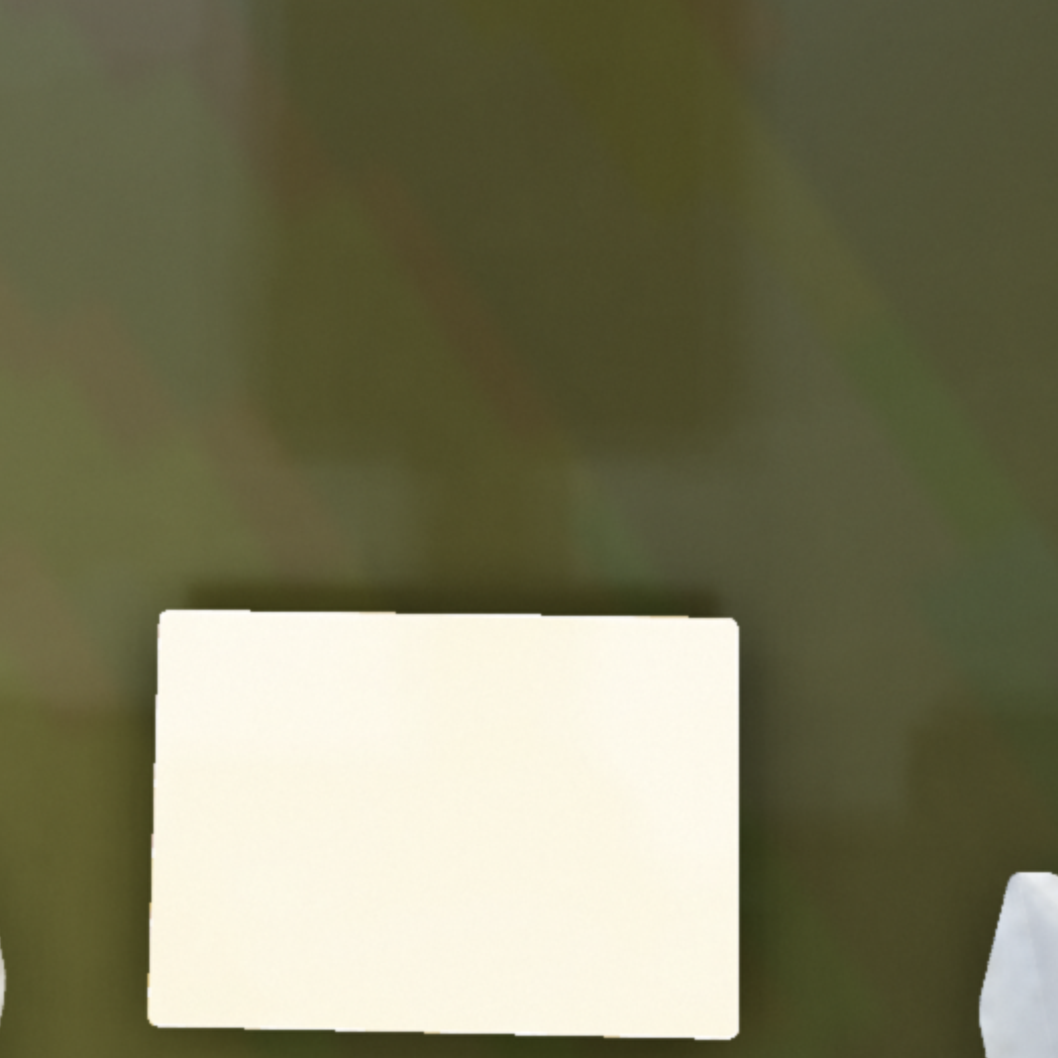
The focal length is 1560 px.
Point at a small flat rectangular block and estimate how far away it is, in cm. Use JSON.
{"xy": [404, 901], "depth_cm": 12.7}
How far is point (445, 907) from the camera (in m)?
0.13
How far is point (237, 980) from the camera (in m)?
0.13
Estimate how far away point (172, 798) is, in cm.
12.8
